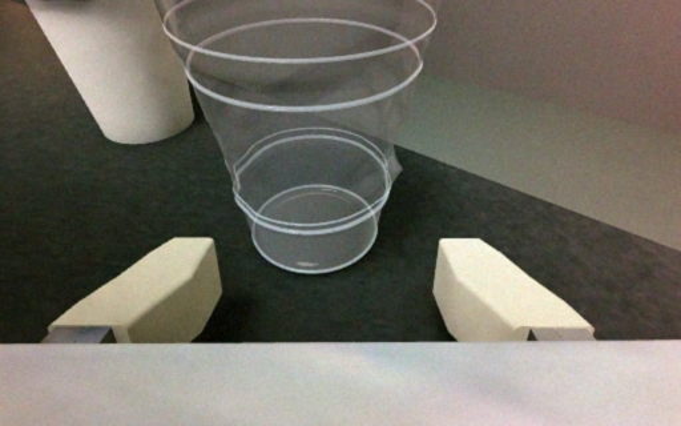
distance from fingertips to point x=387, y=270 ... 2 in.
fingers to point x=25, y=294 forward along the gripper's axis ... 1 in.
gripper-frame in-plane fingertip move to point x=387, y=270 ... 1 in to the right, then 1 in down.
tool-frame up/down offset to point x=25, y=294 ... 1 in down.
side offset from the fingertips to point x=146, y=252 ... 4 in to the left.
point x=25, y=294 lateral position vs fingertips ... 5 in to the left.
